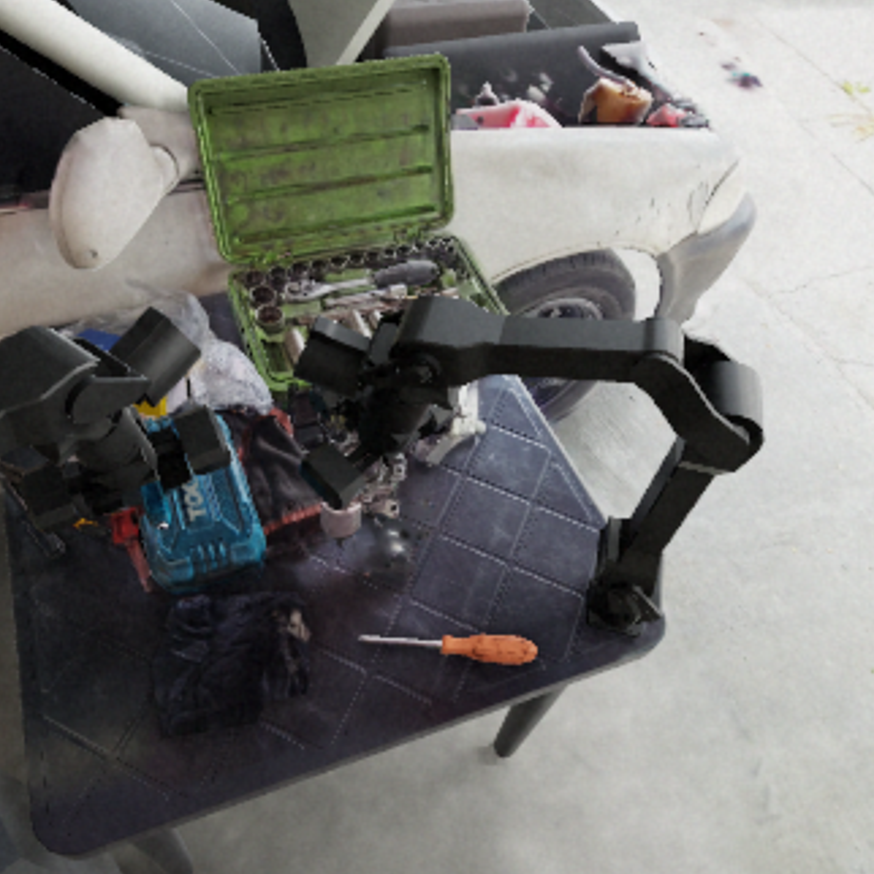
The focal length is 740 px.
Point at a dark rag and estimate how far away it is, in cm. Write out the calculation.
Pixel: (261, 633)
Endpoints: (152, 671), (306, 649)
Size in the image = sqrt((306 - 152)^2 + (671 - 649)^2) = 156 px
Physical size ≈ 17.0 cm
Depth = focal length * physical size / size in the image = 740 * 17.0 / 156 = 80.6 cm
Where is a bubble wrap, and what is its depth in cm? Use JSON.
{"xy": [226, 384], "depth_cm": 96.8}
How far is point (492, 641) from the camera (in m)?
0.848
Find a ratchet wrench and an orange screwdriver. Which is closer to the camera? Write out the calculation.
Ratchet wrench: at (408, 270), depth ≈ 116.7 cm
Orange screwdriver: at (506, 652), depth ≈ 84.1 cm
Compare the depths: 84.1 < 116.7
Answer: orange screwdriver
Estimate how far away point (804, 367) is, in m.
2.184
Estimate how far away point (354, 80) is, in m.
1.082
